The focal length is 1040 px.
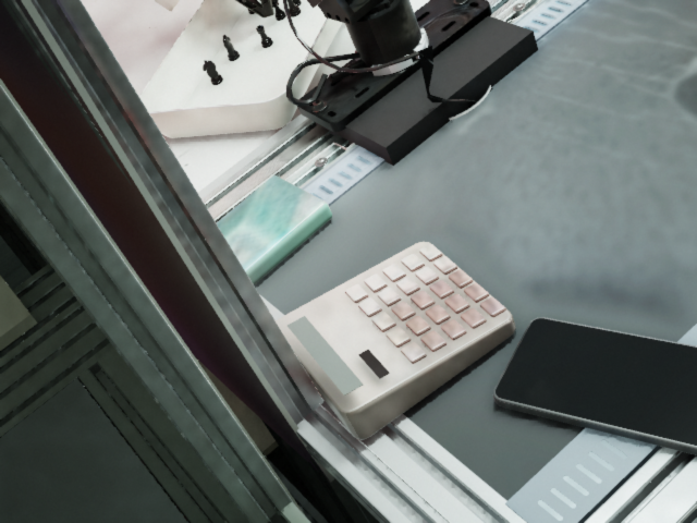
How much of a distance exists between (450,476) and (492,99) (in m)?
0.386

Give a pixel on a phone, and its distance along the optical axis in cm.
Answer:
(572, 382), 66.8 cm

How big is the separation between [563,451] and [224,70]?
633 mm

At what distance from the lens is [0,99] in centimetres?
47.1

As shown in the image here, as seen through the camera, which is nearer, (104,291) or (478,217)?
(104,291)

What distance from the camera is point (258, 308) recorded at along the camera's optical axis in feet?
2.211

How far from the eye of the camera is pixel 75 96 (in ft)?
1.789

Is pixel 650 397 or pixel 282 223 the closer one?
pixel 650 397

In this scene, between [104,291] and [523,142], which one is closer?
[104,291]

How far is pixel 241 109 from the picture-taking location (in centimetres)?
98.7

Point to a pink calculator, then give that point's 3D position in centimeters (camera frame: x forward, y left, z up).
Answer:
[378,369], at (70.8, -2.0, -7.3)

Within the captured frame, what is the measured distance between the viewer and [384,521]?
0.666m

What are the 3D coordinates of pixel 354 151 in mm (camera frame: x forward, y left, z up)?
(941, -5, 99)

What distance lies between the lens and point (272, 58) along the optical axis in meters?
1.102

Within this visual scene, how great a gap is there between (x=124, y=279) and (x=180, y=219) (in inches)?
3.33

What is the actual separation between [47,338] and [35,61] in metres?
0.405

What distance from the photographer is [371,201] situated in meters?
0.886

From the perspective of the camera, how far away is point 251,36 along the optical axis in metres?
1.153

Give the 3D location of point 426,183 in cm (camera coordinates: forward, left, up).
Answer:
(87.7, -6.5, 6.5)
